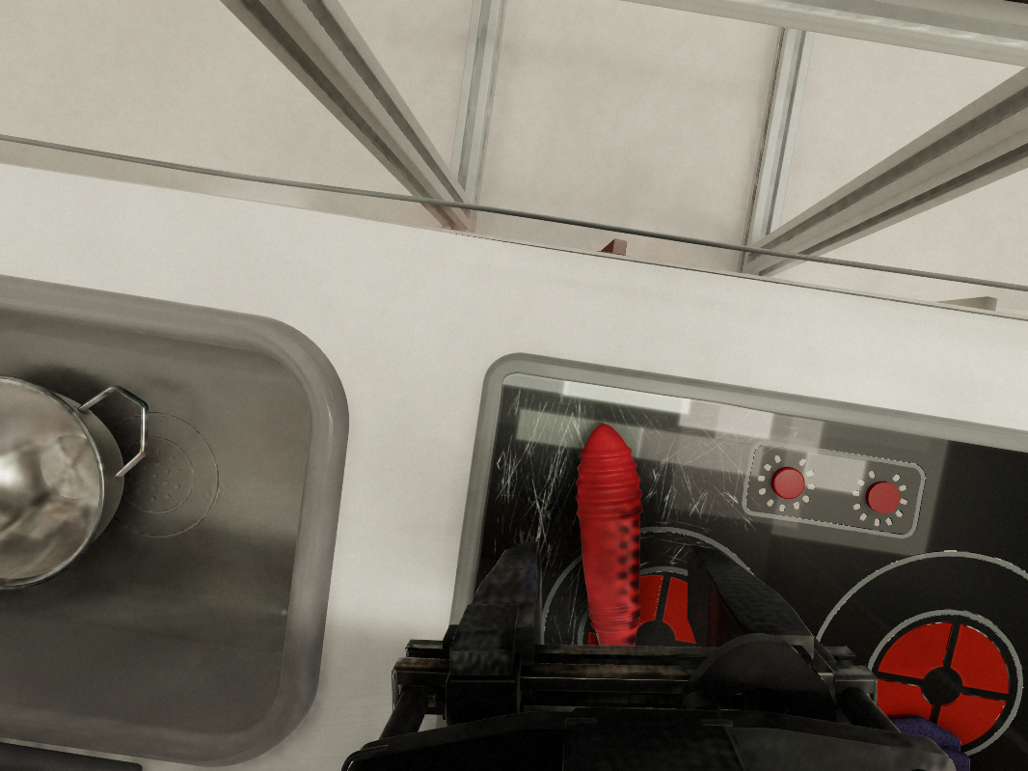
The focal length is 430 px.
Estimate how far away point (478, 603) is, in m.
0.102
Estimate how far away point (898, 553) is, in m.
0.167
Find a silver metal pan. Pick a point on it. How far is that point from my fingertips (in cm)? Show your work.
Where the fingertips would meet: at (612, 582), depth ≈ 13.6 cm
Silver metal pan: at (66, 484), depth ≈ 22.5 cm
Forward = object depth − fingertip depth = 22.5 − 13.6 = 8.9 cm
Right of the fingertips ≈ -27.4 cm
Down from the fingertips ≈ -1.1 cm
Total distance = √(forward² + right² + down²) = √(8.9² + (-27.4)² + (-1.1)²) = 28.8 cm
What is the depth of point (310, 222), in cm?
16.5
